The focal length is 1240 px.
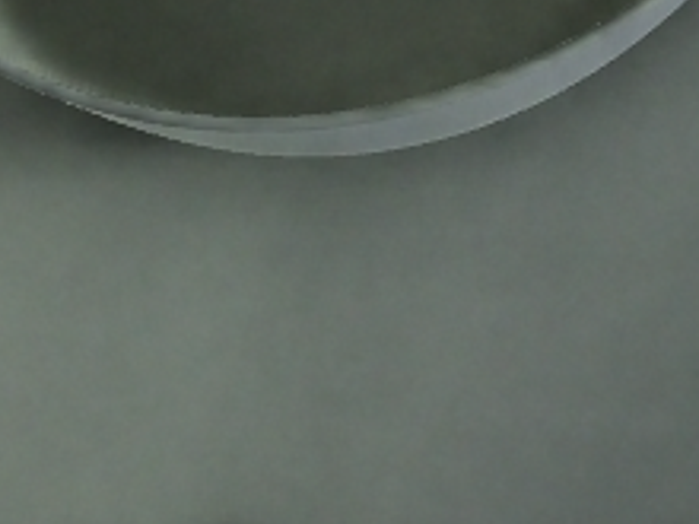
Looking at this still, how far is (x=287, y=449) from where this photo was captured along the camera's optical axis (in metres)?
0.222

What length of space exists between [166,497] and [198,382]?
2.1 cm

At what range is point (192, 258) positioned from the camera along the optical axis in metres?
0.231

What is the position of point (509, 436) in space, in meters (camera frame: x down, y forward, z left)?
(0.031, 0.217, -0.028)

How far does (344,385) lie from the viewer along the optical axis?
22.2 centimetres

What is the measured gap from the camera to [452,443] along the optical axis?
0.218 metres

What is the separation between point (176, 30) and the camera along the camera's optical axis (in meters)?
0.231

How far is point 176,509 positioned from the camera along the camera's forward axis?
0.222m

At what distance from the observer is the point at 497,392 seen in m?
0.219

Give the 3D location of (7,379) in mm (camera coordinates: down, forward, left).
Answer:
(22, 231, 65)

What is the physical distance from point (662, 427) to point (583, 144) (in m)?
0.052

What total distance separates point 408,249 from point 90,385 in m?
0.064

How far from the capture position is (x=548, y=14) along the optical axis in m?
0.220

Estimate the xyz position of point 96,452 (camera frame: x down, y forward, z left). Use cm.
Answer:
(3.5, 22.6, 4.7)

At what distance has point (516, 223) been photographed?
224 mm

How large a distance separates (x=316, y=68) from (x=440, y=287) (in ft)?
0.150
